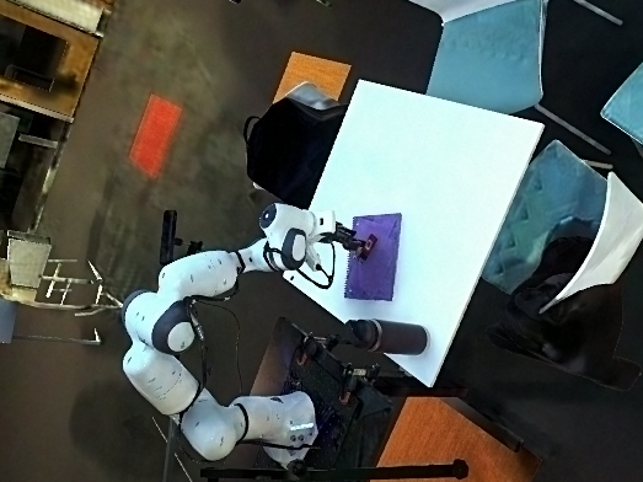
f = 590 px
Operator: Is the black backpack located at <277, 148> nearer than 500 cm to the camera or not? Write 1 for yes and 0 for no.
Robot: 1
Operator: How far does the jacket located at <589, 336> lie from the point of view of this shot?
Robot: 142 cm
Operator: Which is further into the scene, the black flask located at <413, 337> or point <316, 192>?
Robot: point <316, 192>
